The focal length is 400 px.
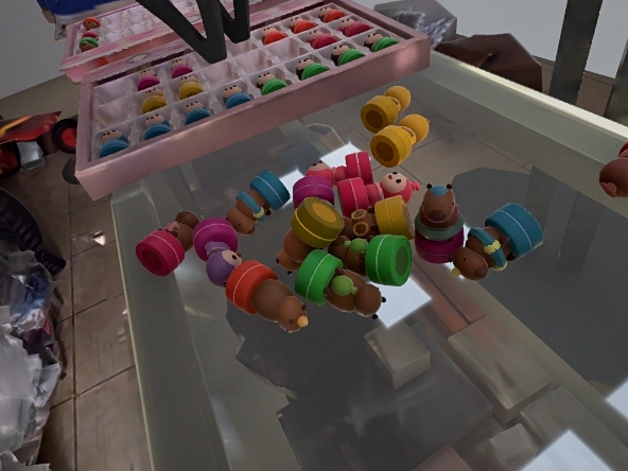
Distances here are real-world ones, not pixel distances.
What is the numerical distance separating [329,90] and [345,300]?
0.633 ft

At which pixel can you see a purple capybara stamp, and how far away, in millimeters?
(436,233), 173 millimeters

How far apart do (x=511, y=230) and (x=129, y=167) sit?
245 mm

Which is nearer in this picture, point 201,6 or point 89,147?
point 201,6

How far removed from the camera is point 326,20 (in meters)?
0.394

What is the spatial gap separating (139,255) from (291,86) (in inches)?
6.41

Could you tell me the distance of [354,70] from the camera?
30.1 cm

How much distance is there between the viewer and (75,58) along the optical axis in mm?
470

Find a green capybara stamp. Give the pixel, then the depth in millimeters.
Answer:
(366, 299), 161 millimeters

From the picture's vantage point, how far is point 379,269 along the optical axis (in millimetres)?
170

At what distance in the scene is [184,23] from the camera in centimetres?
25.9

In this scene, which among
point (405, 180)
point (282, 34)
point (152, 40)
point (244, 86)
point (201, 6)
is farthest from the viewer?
point (152, 40)

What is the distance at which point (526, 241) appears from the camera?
16.5cm

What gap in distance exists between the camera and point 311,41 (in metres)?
0.369

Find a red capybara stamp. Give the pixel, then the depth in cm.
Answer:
[179, 240], 21.8 cm

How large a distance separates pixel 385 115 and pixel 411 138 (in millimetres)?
30

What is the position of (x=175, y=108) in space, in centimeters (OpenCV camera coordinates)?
(-11.0, -10.1, 32.6)

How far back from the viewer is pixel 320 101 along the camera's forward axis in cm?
30.8

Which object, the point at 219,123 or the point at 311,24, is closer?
the point at 219,123

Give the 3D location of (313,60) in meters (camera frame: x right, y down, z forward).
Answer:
(0.000, -0.149, 0.345)
